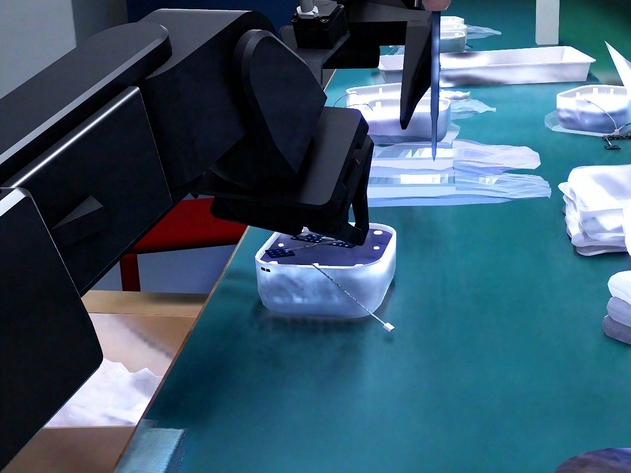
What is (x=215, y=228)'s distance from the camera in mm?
2106

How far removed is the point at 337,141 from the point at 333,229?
2.00 inches

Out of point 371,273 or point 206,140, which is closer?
point 206,140

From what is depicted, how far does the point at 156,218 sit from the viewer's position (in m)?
0.48

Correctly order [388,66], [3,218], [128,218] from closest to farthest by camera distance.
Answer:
[3,218] < [128,218] < [388,66]

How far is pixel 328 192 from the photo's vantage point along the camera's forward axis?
0.58 m

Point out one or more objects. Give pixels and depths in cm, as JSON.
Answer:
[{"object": "clear bag", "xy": [397, 192], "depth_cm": 102.1}, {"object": "white tray", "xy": [461, 70], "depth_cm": 157.5}, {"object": "thin pointed rod", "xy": [437, 16], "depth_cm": 47.1}, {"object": "small circuit board", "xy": [314, 238], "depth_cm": 69.1}, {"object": "white housing", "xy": [600, 104], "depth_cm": 121.3}]

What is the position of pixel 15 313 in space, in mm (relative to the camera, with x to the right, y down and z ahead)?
(-103, 26, 361)

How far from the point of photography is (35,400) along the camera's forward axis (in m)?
0.37

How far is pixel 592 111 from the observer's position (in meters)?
1.22

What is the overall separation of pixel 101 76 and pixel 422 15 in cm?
41.6

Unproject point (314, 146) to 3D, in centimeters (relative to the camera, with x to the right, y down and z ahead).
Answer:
(-0.1, -5.2, 60.3)

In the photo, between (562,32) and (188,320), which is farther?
(562,32)

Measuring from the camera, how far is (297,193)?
0.59 m

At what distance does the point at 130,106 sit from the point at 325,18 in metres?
0.21

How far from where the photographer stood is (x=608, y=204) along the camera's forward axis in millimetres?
813

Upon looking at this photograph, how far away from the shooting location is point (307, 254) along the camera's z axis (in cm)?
73.6

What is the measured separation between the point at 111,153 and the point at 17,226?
9.4cm
